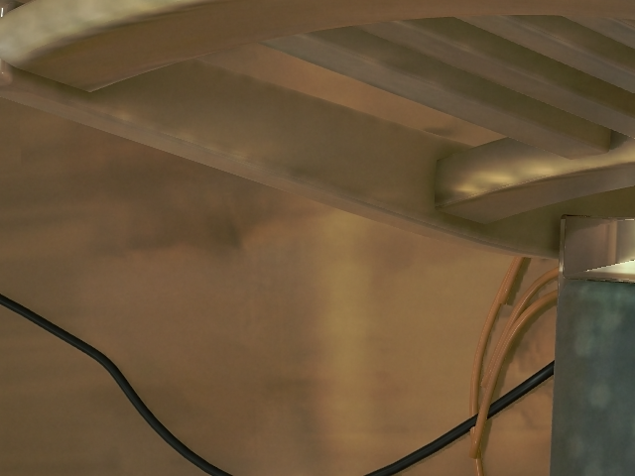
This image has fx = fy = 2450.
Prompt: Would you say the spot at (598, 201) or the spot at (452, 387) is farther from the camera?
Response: The spot at (452, 387) is farther.

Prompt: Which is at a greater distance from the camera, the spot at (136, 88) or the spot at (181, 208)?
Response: It would be the spot at (181, 208).

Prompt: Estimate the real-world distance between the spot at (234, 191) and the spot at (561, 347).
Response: Roughly 75cm.

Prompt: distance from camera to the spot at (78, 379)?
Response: Somewhere near 212cm.

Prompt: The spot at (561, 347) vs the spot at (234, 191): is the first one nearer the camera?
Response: yes

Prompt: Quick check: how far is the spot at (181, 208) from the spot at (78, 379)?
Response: Straight line: 19cm.

